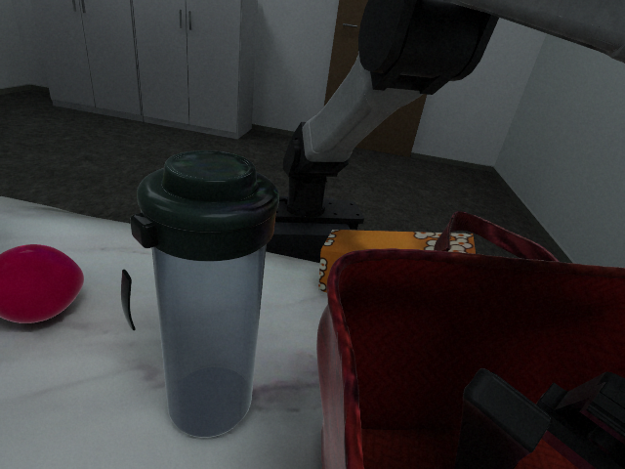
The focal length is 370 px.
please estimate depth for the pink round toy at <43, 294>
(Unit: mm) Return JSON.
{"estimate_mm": 328}
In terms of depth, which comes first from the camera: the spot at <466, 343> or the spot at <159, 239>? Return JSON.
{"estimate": "spot at <159, 239>"}
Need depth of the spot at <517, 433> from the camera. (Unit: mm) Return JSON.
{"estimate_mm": 98}
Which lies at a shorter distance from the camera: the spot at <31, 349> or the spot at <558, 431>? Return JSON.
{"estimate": "spot at <558, 431>"}
